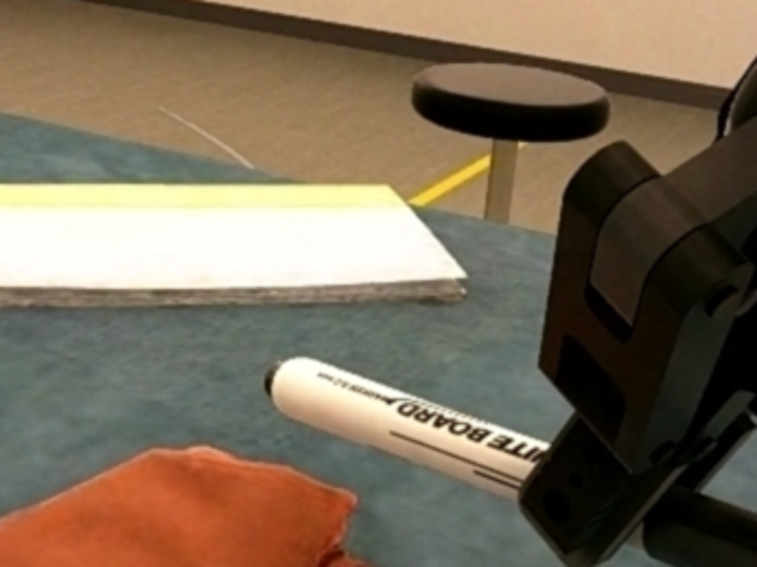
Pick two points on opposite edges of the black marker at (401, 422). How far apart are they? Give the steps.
Real size ≈ 1.4 cm
Endpoints: (391, 453), (411, 396)
Size in the image = sqrt((411 - 391)^2 + (453 - 396)^2) = 60 px
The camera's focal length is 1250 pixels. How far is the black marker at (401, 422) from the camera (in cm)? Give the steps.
Distance from the camera = focal length * real size / size in the image = 1250 * 1.4 / 60 = 29.2 cm
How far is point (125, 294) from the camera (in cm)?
49.3
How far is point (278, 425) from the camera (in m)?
0.412
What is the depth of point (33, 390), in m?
0.420
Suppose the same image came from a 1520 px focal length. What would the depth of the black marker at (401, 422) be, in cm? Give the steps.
Distance from the camera = focal length * real size / size in the image = 1520 * 1.4 / 60 = 35.5 cm
